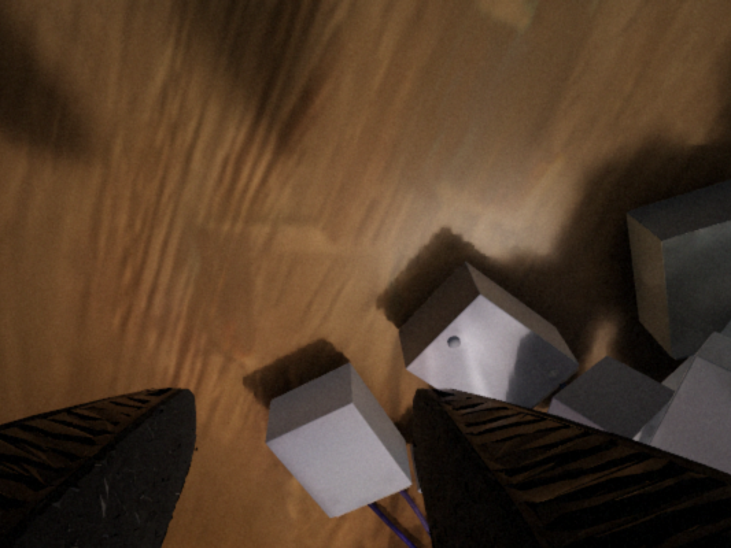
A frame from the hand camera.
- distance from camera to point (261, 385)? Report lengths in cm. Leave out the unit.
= 15.3
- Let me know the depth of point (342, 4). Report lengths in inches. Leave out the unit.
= 4.4
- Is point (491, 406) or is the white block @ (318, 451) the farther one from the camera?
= white block @ (318, 451)
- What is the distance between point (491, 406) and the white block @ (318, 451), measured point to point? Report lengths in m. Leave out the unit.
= 0.075
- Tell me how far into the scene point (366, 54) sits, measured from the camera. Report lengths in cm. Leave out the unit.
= 11.6
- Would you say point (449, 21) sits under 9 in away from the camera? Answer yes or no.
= yes
